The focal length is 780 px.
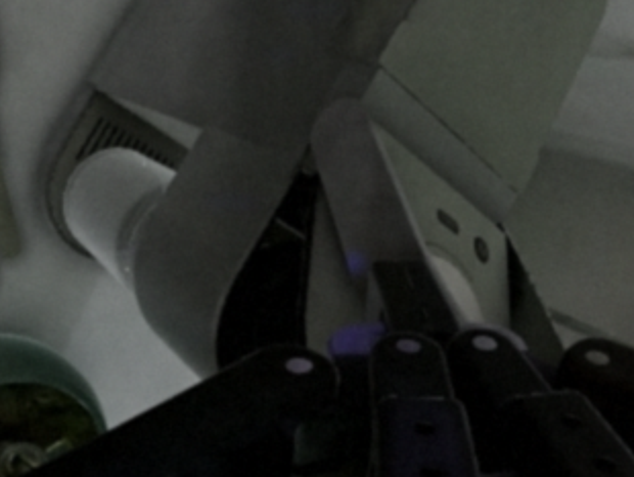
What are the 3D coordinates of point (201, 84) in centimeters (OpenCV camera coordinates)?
(-5.9, -7.9, 39.2)

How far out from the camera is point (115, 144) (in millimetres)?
531

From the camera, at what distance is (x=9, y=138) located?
19.77 inches

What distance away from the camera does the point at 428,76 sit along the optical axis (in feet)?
1.02

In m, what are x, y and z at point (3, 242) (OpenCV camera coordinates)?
(-0.219, 0.005, 0.516)

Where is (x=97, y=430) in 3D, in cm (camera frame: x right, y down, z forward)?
(-14.6, 13.1, 50.1)

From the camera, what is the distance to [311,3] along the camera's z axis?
13.87 inches

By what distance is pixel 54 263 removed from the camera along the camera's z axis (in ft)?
1.79

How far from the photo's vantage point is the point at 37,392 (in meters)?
0.47

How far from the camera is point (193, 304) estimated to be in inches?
12.50

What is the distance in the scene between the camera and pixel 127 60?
481mm

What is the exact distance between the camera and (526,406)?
99 millimetres
